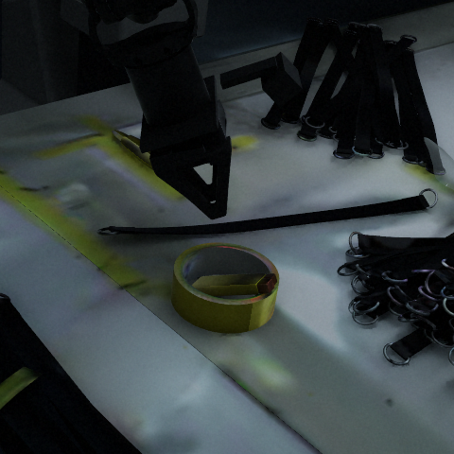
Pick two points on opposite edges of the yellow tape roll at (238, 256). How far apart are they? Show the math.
Real size ≈ 8.9 cm
Opposite edges: (172, 279), (276, 296)
Size in pixels = √((276 − 172)² + (296 − 279)²) = 105 px
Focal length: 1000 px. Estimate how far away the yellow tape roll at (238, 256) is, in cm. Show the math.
Depth = focal length × real size / size in pixels = 1000 × 8.9 / 105 = 84.8 cm
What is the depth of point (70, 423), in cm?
69.7
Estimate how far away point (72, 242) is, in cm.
93.0
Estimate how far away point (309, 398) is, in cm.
78.6
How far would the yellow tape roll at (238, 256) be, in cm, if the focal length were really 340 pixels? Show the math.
Depth = focal length × real size / size in pixels = 340 × 8.9 / 105 = 28.8 cm
